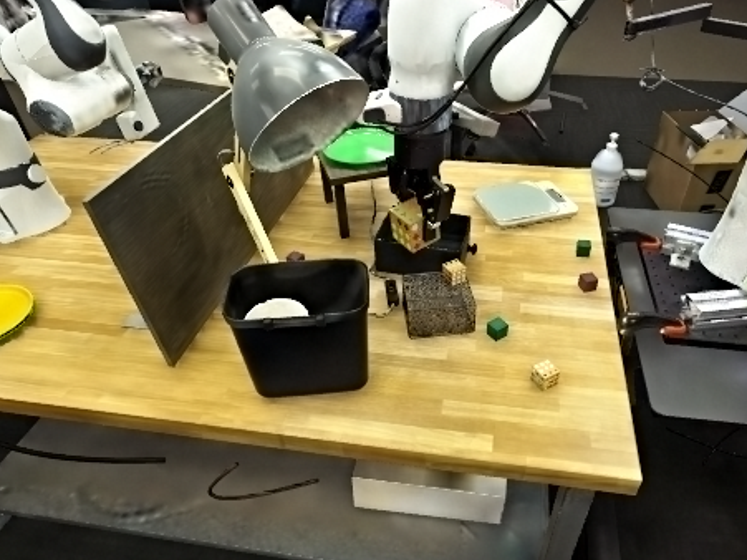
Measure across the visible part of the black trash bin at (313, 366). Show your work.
Actual size: about 17.5 cm
Edge pixels: (232, 332), (367, 324)
Size in the image = sqrt((367 - 232)^2 + (332 - 324)^2) = 135 px
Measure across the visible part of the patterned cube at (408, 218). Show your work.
Actual size: about 7.7 cm
Edge pixels: (400, 203), (423, 246)
Size in the image = sqrt((423 - 400)^2 + (246 - 203)^2) = 49 px
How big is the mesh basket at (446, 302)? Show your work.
Actual size: about 11.9 cm
Edge pixels: (402, 307), (474, 299)
Size in the image = sqrt((474 - 402)^2 + (307 - 299)^2) = 72 px
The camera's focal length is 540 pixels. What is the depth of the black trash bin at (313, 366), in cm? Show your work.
Distance = focal length * actual size / size in the image = 540 * 17.5 / 135 = 70.0 cm
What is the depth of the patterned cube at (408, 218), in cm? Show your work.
Distance = focal length * actual size / size in the image = 540 * 7.7 / 49 = 84.9 cm
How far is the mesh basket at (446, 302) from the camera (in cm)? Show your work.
Distance = focal length * actual size / size in the image = 540 * 11.9 / 72 = 89.2 cm
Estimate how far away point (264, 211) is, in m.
1.120
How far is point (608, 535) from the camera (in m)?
1.287
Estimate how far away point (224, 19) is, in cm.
56.0
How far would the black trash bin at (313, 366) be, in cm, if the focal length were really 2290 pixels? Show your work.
Distance = focal length * actual size / size in the image = 2290 * 17.5 / 135 = 296.9 cm
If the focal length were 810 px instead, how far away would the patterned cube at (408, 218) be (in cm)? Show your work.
Distance = focal length * actual size / size in the image = 810 * 7.7 / 49 = 127.3 cm
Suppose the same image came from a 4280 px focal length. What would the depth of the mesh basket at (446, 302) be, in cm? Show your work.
Distance = focal length * actual size / size in the image = 4280 * 11.9 / 72 = 707.4 cm
